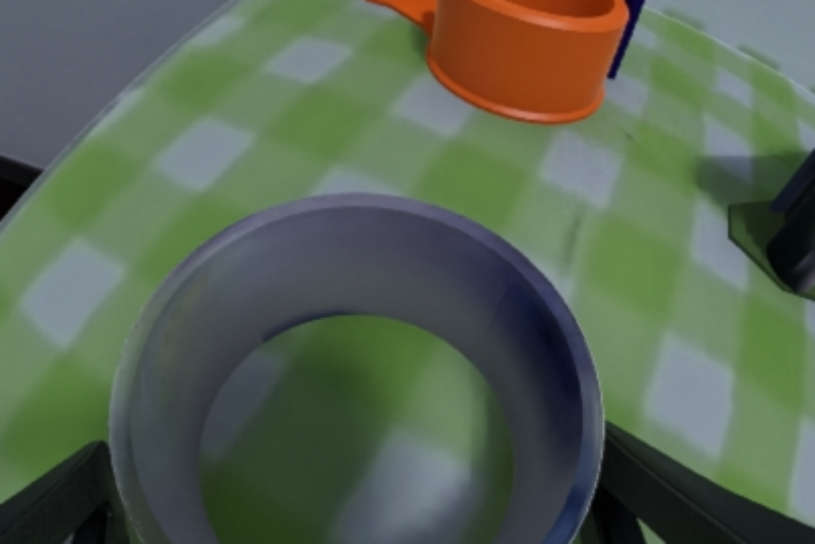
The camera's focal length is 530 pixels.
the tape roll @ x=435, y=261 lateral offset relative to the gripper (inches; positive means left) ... -0.8
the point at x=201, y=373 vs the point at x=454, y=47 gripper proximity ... point at x=201, y=373
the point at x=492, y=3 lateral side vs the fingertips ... right
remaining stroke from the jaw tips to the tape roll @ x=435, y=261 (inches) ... 1.3
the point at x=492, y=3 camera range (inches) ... 5.7
